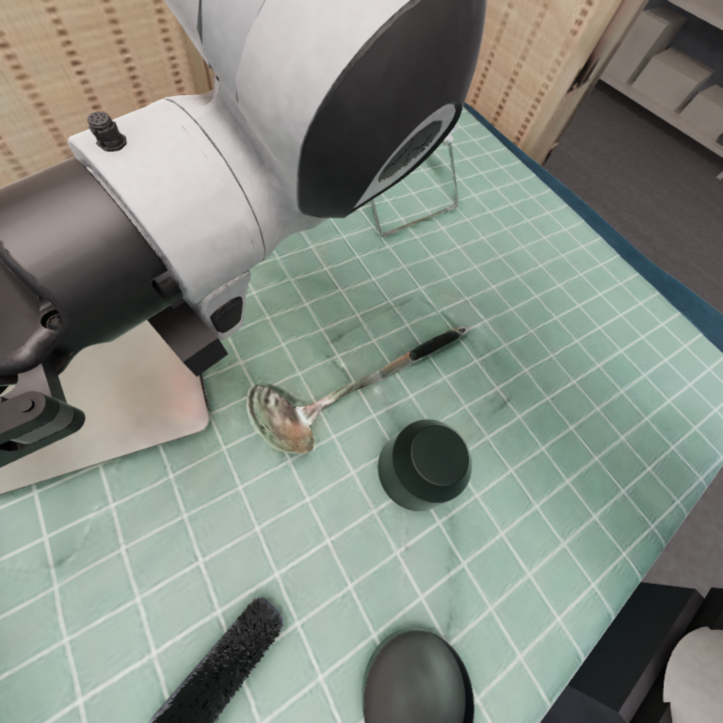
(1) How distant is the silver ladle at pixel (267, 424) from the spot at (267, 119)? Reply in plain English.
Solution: The distance separating the spot at (267, 119) and the silver ladle at pixel (267, 424) is roughly 257 mm.
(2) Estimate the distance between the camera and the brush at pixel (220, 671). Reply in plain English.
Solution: The depth of the brush at pixel (220, 671) is 251 mm.
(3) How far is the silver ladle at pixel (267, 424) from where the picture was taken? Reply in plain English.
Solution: The camera sees the silver ladle at pixel (267, 424) at a depth of 329 mm.
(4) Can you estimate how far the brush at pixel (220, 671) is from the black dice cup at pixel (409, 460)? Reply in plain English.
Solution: The black dice cup at pixel (409, 460) and the brush at pixel (220, 671) are 200 mm apart.
